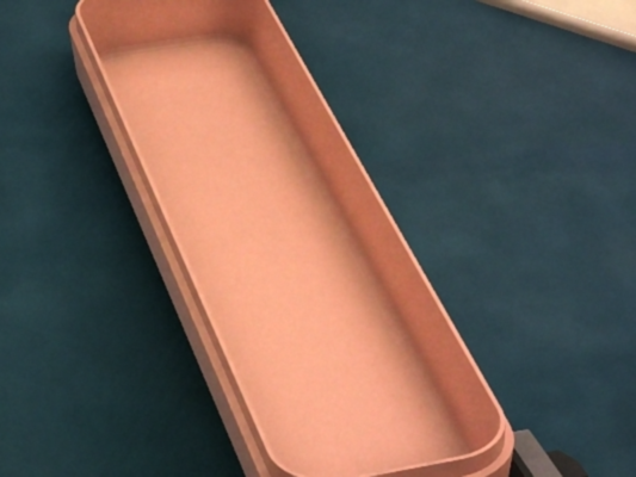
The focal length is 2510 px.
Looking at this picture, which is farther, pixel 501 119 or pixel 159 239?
pixel 501 119

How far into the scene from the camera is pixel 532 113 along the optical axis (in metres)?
0.612

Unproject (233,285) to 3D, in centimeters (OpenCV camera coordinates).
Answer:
(-1.8, 1.0, 52.9)

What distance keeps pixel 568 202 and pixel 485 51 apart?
0.052m

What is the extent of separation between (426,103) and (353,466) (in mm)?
154

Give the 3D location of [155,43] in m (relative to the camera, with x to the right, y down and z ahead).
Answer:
(-0.039, -0.047, 0.612)

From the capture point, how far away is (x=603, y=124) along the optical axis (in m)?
0.611

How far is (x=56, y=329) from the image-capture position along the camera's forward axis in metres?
0.557

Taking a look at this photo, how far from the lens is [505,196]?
1.947ft

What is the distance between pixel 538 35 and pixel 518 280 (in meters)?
0.082

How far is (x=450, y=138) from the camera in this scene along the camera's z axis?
1.983 ft

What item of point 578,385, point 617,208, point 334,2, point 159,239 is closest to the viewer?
point 159,239

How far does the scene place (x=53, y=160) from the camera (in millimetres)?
591

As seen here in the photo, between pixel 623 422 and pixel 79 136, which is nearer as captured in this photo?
pixel 623 422

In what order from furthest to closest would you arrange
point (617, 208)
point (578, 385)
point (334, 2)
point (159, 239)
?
point (334, 2)
point (617, 208)
point (578, 385)
point (159, 239)

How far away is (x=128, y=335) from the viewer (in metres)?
0.558

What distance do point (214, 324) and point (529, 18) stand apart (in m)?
0.179

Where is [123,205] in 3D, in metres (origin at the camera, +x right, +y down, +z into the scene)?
(-0.045, -0.008, 0.583)

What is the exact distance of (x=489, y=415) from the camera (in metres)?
0.470

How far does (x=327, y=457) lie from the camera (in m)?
0.482
